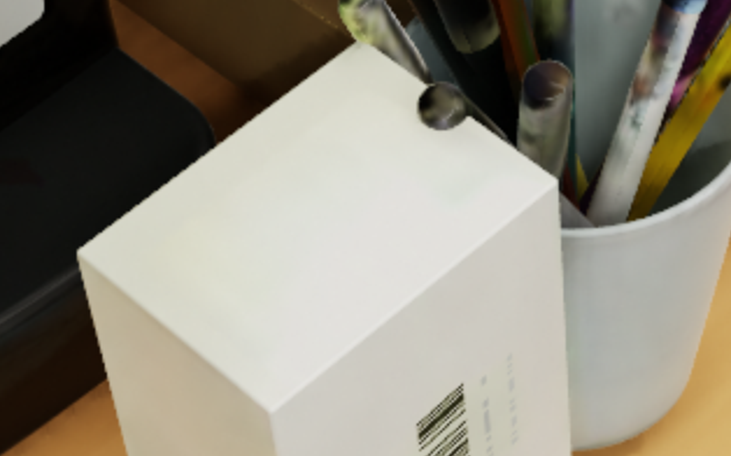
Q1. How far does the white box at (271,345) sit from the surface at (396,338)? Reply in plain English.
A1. The surface at (396,338) and the white box at (271,345) sit about 24mm from each other.

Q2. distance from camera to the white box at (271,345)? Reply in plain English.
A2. The estimated depth of the white box at (271,345) from the camera is 531mm.

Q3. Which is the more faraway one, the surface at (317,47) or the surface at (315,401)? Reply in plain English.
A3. Of the two, the surface at (317,47) and the surface at (315,401), the farther is the surface at (317,47).

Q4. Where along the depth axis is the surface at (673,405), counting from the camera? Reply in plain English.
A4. The range from the camera to the surface at (673,405) is 668mm.

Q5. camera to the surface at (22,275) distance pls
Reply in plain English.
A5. The surface at (22,275) is at a depth of 650mm.

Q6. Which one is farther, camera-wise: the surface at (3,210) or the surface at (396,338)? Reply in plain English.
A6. Checking the surface at (3,210) against the surface at (396,338), the farther from the camera turns out to be the surface at (3,210).

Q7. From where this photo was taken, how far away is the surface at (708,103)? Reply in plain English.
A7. The camera is separated from the surface at (708,103) by 622mm.

